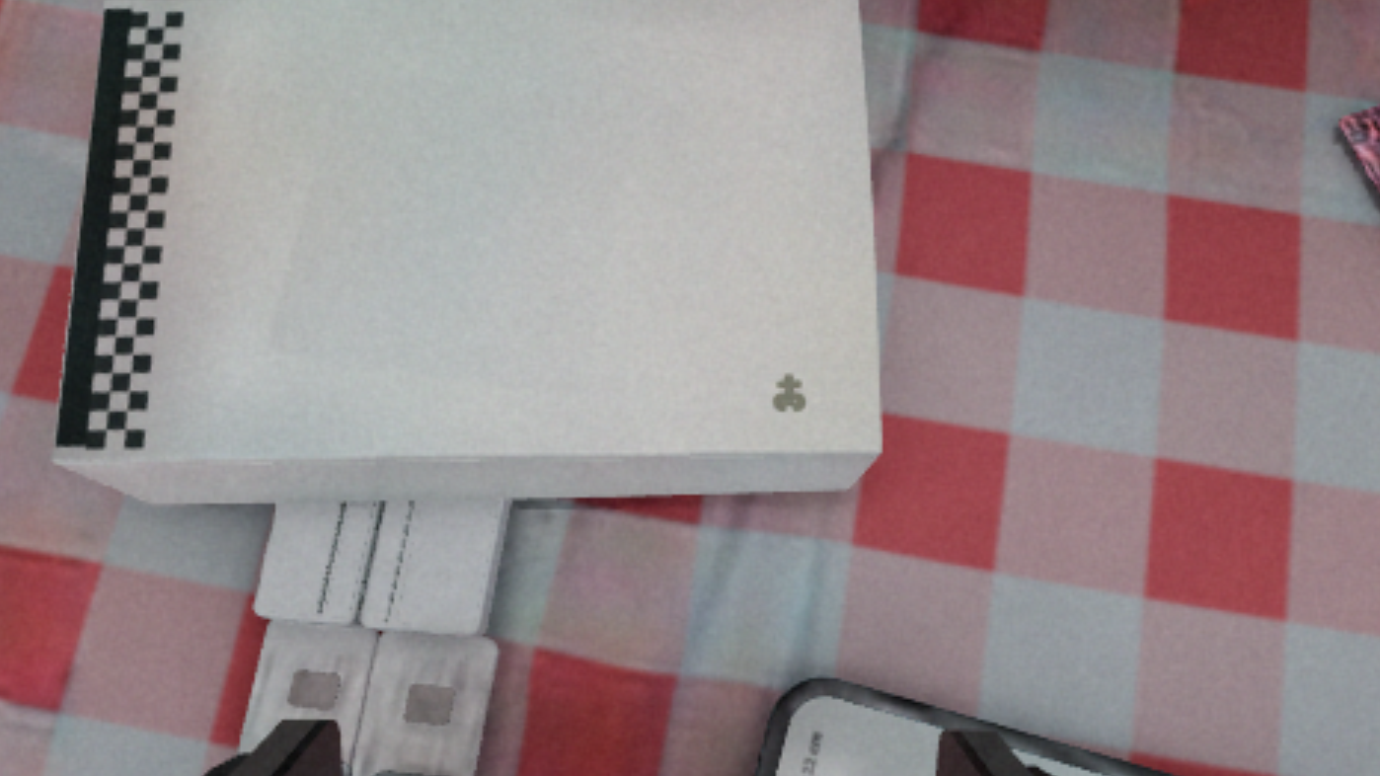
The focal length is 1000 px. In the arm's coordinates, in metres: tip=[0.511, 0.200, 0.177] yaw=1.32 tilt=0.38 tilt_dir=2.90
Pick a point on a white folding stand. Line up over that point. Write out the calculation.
White folding stand: at (433, 629)
Where the gripper would land: (646, 742)
Gap right in the picture ≈ -0.056 m
Gap up in the picture ≈ 0.028 m
Picture right, in the arm's axes = (cos(yaw), sin(yaw)) = (cos(1.32), sin(1.32)) = (0.248, 0.969)
Picture up, in the arm's axes = (-sin(yaw), cos(yaw)) = (-0.969, 0.248)
Move = gap right · picture right + gap up · picture up = -0.056 · (0.248, 0.969) + 0.028 · (-0.969, 0.248) = (-0.041, -0.047) m
Goal = tip + move = (0.511, 0.200) + (-0.041, -0.047) = (0.470, 0.153) m
Distance to move = √((-0.041)² + (-0.047)²) = 0.062 m
Already lined up (within 0.02 m)? 0.062 ≥ 0.02, so no
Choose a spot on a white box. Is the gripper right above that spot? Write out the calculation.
White box: at (350, 167)
Where the gripper would land: (646, 742)
Gap right in the picture ≈ -0.072 m
Gap up in the picture ≈ 0.133 m
Picture right, in the arm's axes = (cos(yaw), sin(yaw)) = (cos(1.32), sin(1.32)) = (0.248, 0.969)
Picture up, in the arm's axes = (-sin(yaw), cos(yaw)) = (-0.969, 0.248)
Move = gap right · picture right + gap up · picture up = -0.072 · (0.248, 0.969) + 0.133 · (-0.969, 0.248) = (-0.147, -0.037) m
Goal = tip + move = (0.511, 0.200) + (-0.147, -0.037) = (0.364, 0.163) m
Distance to move = √((-0.147)² + (-0.037)²) = 0.152 m
Lined up (within 0.02 m)? 0.152 ≥ 0.02, so no
